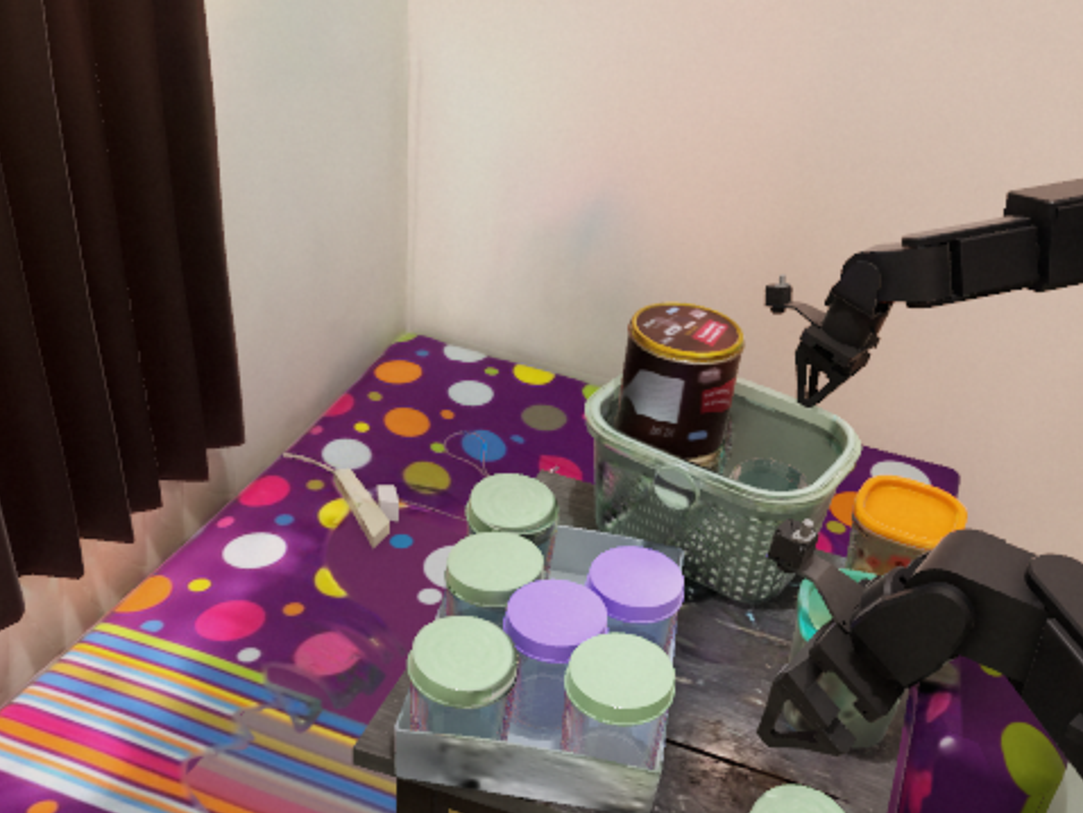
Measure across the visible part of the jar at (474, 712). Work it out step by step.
Actual size ≈ 8.8 cm
Edges: (410, 711), (511, 713)
Size in pixels = sqrt((511 - 410)^2 + (713 - 711)^2) = 101 px
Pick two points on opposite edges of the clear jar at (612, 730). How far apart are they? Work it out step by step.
Actual size ≈ 8.9 cm
Edges: (562, 722), (661, 739)
Size in pixels = sqrt((661 - 562)^2 + (739 - 722)^2) = 100 px
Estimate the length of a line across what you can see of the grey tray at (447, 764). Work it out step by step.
Actual size ≈ 24.6 cm
Edges: (394, 735), (661, 770)
Size in pixels = sqrt((661 - 394)^2 + (770 - 735)^2) = 269 px
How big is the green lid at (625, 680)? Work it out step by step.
Actual size ≈ 9.6 cm
Edges: (564, 680), (675, 680)
Size in pixels = 675 - 564 = 111 px
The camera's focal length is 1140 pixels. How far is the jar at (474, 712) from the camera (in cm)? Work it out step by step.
Distance from the camera = focal length * actual size / size in pixels = 1140 * 8.8 / 101 = 99.3 cm
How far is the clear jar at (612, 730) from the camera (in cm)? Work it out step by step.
Distance from the camera = focal length * actual size / size in pixels = 1140 * 8.9 / 100 = 101.5 cm
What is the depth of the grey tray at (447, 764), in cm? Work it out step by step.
Distance from the camera = focal length * actual size / size in pixels = 1140 * 24.6 / 269 = 104.3 cm
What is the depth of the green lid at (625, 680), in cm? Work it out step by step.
Distance from the camera = focal length * actual size / size in pixels = 1140 * 9.6 / 111 = 98.6 cm
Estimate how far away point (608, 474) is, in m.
1.294
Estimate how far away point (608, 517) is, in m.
1.332
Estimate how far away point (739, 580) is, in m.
1.270
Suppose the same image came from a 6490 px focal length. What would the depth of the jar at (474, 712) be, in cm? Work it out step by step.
Distance from the camera = focal length * actual size / size in pixels = 6490 * 8.8 / 101 = 565.5 cm
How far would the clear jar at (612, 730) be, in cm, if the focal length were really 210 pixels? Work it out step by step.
Distance from the camera = focal length * actual size / size in pixels = 210 * 8.9 / 100 = 18.7 cm
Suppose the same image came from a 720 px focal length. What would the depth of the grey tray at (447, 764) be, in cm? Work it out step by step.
Distance from the camera = focal length * actual size / size in pixels = 720 * 24.6 / 269 = 65.8 cm
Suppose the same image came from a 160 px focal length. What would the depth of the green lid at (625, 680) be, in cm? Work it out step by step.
Distance from the camera = focal length * actual size / size in pixels = 160 * 9.6 / 111 = 13.8 cm
